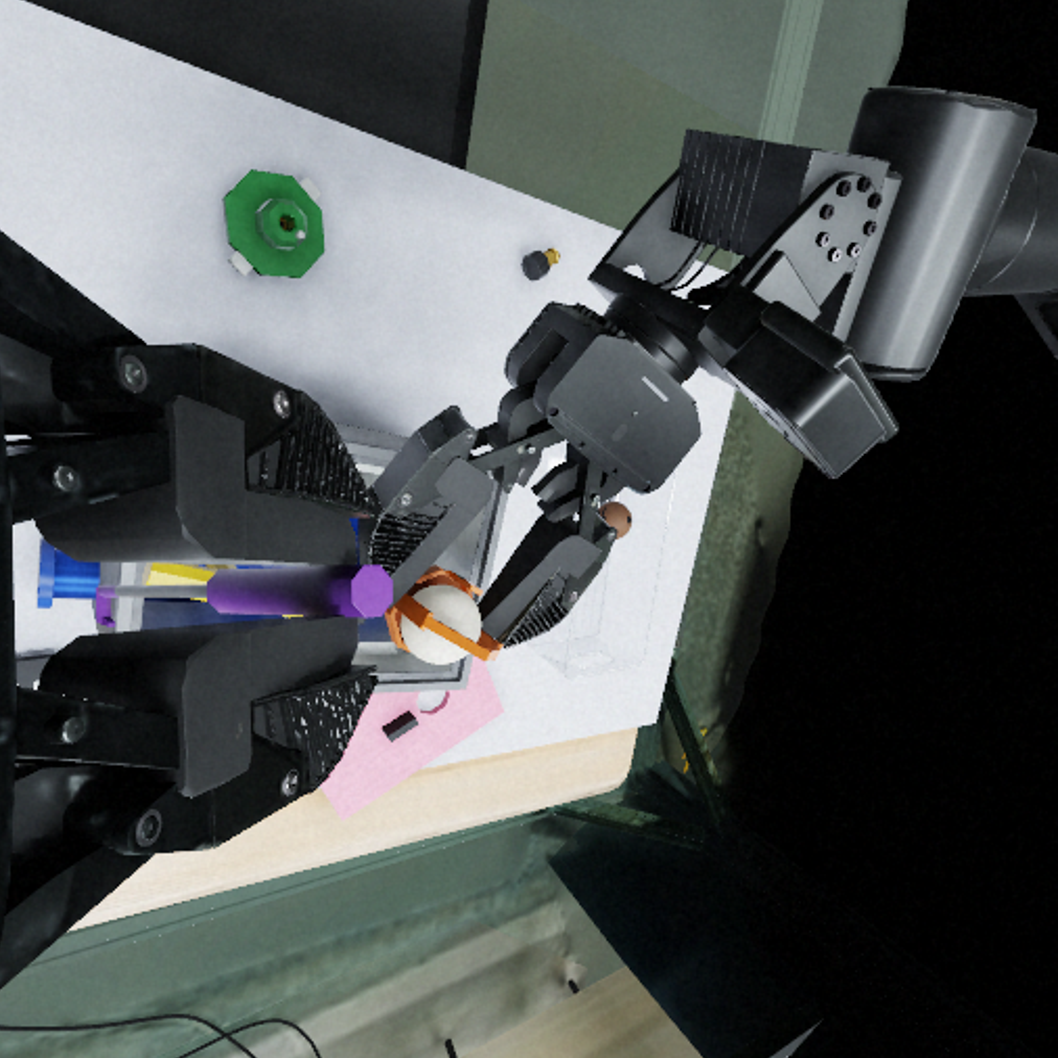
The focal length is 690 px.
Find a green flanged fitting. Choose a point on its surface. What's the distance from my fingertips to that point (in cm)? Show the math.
Where the fingertips would meet: at (341, 590), depth ≈ 19.8 cm
Green flanged fitting: at (277, 249), depth ≈ 44.0 cm
Forward = object depth - fingertip depth = 44.0 - 19.8 = 24.2 cm
Right of the fingertips ≈ -12.0 cm
Down from the fingertips ≈ -21.9 cm
Straight-line distance = √(forward² + right² + down²) = √(24.2² + (-12.0)² + (-21.9)²) = 34.8 cm
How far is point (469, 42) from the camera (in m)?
0.759
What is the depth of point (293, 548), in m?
0.154
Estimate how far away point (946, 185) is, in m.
0.302
